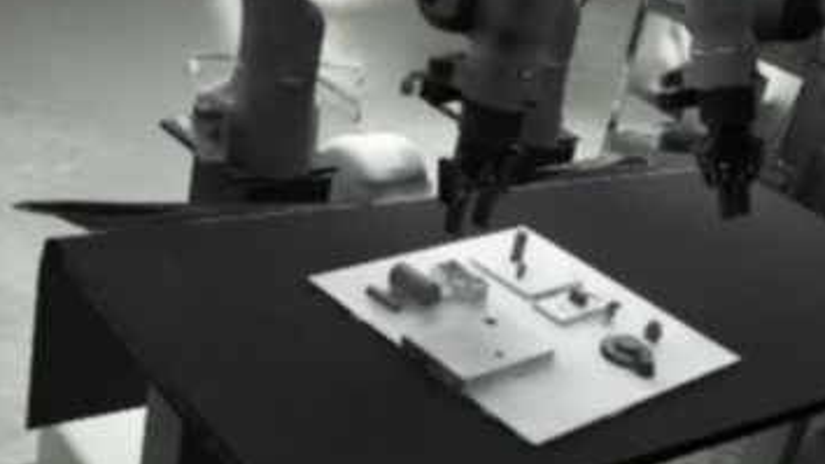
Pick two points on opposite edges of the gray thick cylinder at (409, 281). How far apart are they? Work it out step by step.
True size ≈ 6.7 cm
Edge pixels: (391, 269), (437, 300)
Apparent size = √((437 - 391)² + (300 - 269)²) = 55 px
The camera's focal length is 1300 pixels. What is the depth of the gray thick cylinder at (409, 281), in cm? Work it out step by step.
Distance from the camera = focal length × true size / apparent size = 1300 × 6.7 / 55 = 158.4 cm
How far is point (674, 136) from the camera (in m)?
3.30
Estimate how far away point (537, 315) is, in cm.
160.0
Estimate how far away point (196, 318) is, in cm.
142.8
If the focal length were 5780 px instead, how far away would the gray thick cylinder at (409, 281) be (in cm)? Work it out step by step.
Distance from the camera = focal length × true size / apparent size = 5780 × 6.7 / 55 = 704.1 cm
